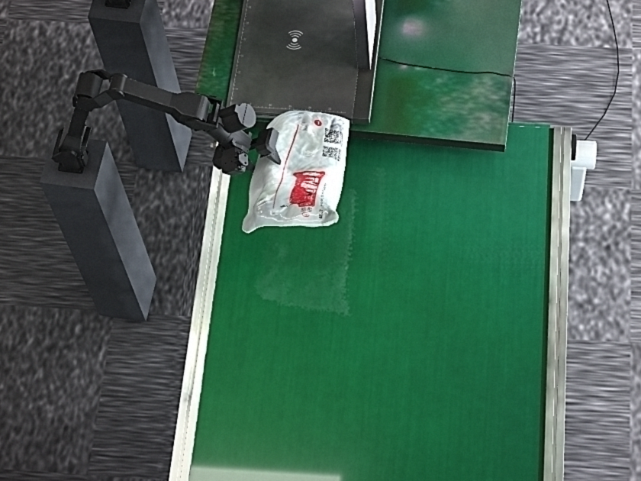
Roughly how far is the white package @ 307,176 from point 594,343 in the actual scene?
Approximately 1.22 metres

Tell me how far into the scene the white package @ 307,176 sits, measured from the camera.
Approximately 3.80 metres

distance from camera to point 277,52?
Approximately 4.09 metres

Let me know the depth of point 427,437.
Approximately 3.72 metres

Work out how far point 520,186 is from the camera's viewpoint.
Approximately 4.01 metres

